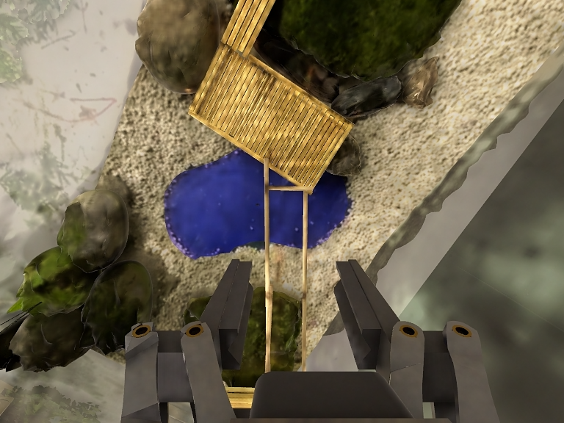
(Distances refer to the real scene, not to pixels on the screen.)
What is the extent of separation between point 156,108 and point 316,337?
235 millimetres

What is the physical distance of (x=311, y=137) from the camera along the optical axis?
179mm

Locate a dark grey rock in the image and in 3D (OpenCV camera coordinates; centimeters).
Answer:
(380, 87), at (6.8, -8.5, 18.3)

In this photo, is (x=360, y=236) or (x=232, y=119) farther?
(x=360, y=236)

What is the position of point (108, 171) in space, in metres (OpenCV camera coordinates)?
(-0.137, -0.032, 0.211)

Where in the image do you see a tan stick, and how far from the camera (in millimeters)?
(268,320), 197 millimeters

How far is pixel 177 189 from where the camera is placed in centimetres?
23.1

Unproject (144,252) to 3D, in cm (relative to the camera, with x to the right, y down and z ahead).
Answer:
(-12.2, 3.7, 23.7)

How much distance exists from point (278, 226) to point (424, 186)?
0.416ft

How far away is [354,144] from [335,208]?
61 mm

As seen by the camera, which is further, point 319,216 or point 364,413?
point 319,216

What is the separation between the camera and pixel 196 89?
174 mm

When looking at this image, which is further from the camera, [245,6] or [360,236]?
[360,236]

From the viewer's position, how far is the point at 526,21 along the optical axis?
0.170m

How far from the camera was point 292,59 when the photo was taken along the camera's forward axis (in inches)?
6.92

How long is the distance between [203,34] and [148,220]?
15.3cm

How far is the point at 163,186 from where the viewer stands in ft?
0.750

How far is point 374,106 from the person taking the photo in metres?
0.188

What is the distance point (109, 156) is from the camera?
0.677 ft

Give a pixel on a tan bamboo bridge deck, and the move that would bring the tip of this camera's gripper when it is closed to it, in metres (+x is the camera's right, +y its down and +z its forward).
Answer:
[263, 108], offset (-0.019, -0.106, 0.010)
